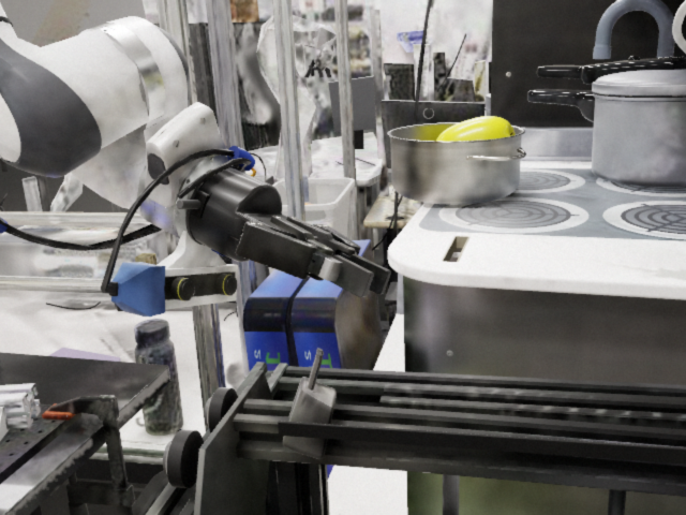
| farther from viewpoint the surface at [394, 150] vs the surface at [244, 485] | the surface at [394, 150] |
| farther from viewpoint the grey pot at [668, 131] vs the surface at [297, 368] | the grey pot at [668, 131] |
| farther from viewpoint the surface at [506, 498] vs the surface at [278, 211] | the surface at [278, 211] |
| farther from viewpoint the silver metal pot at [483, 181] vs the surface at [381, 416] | the silver metal pot at [483, 181] |
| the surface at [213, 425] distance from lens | 34 centimeters |
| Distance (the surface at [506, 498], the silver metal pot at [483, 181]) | 25 centimeters |
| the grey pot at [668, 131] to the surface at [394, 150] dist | 24 centimeters |
